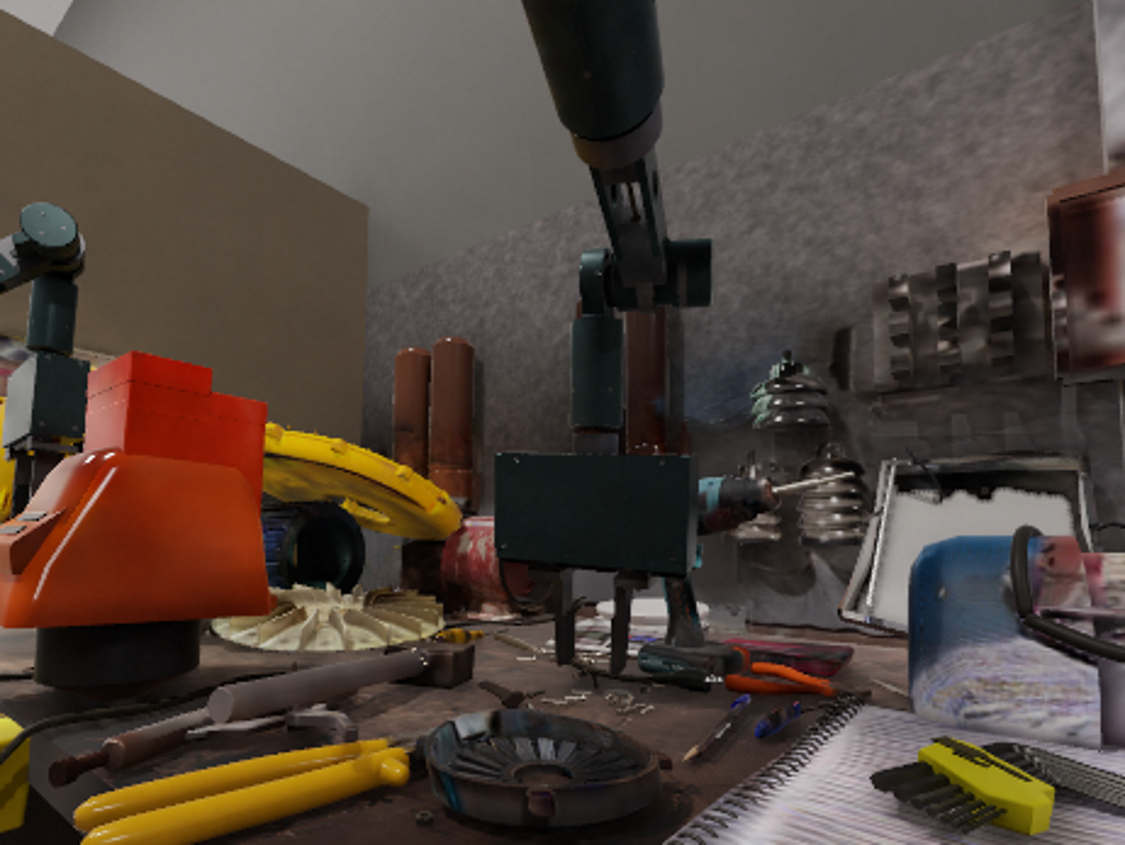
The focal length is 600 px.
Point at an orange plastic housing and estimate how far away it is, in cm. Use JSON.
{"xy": [144, 595], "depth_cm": 41.2}
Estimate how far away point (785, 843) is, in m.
0.188
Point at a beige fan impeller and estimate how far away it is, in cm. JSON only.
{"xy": [361, 627], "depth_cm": 69.5}
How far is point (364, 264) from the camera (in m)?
1.380
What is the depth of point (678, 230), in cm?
90.7
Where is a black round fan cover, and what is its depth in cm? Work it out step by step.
Location: (602, 792)
Edge pixels: (429, 771), (659, 771)
Size in the image = 659 − 429 = 230 px
Real size ≈ 10.1 cm
Depth = focal length × real size ÷ size in the image = 600 × 10.1 ÷ 230 = 26.3 cm
